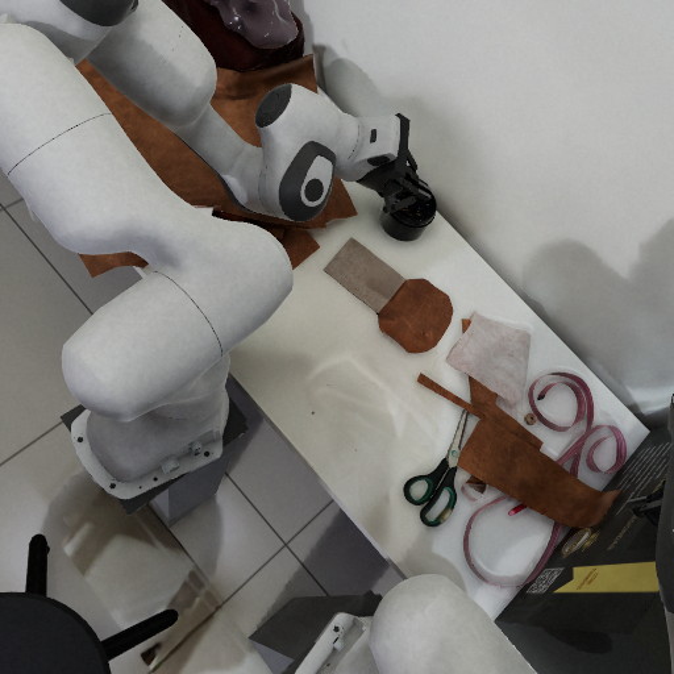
What depth does the camera see the black jar located at (394,224) at, in millimetres?
1118 millimetres
I'm checking: the pale pink offcut located at (479,358) further than 2100 millimetres from the camera?
No
Of the two, the surface at (619,133) and the pink measuring tape located at (575,446), which one is farther back?
The pink measuring tape located at (575,446)
So which is further, the brown leather scrap located at (500,449) or the surface at (138,66)?
The brown leather scrap located at (500,449)
How much farther into the scene does the surface at (656,441) lie than the surface at (583,654), in millimetres?
297 millimetres
